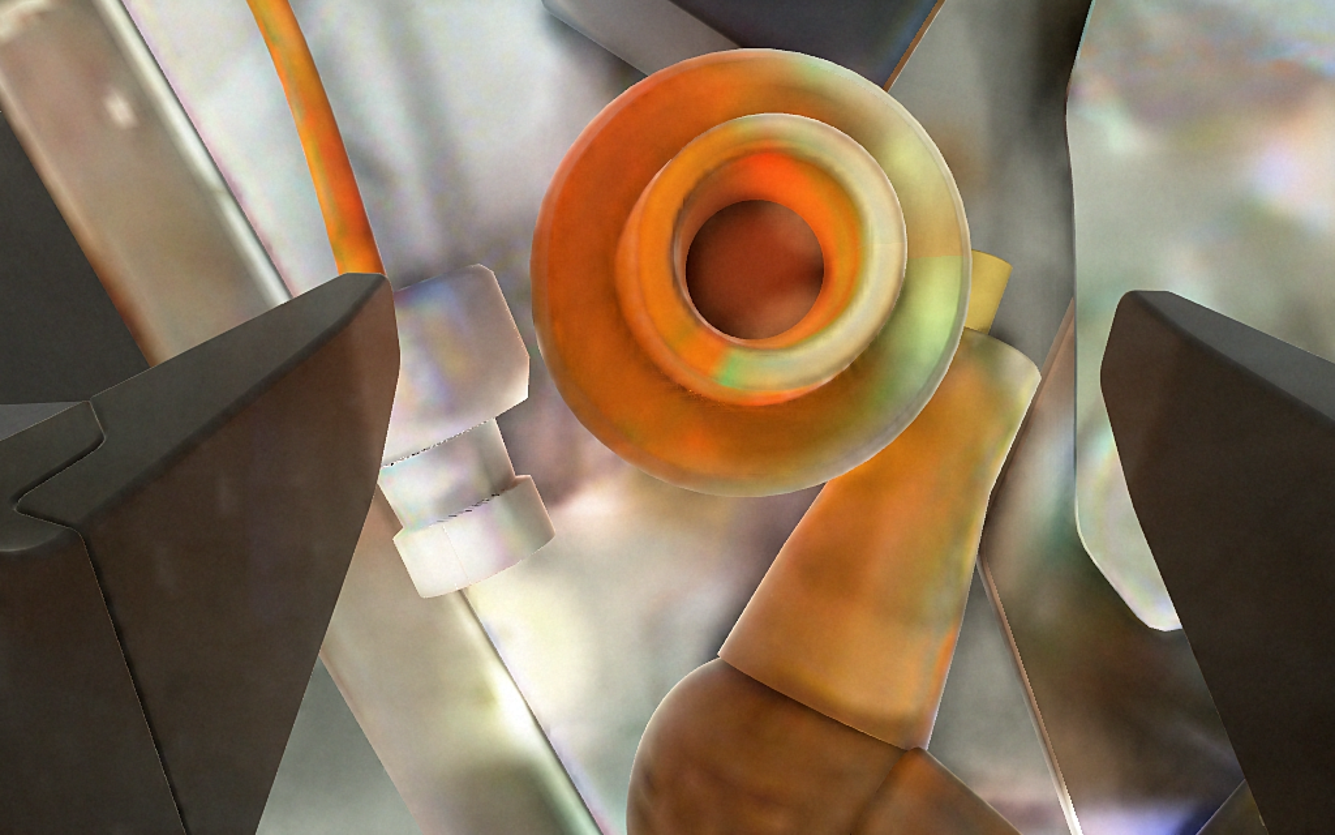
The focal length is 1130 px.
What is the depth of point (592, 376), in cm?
9.9
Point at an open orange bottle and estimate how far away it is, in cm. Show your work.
Pixel: (726, 330)
Edges: (750, 48), (750, 497)
Span in the image = 497 − 48 = 449 px
Physical span ≈ 3.9 cm
Distance = focal length × physical span / span in the image = 1130 × 3.9 / 449 = 9.8 cm
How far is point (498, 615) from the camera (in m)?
0.188
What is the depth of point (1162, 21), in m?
0.155
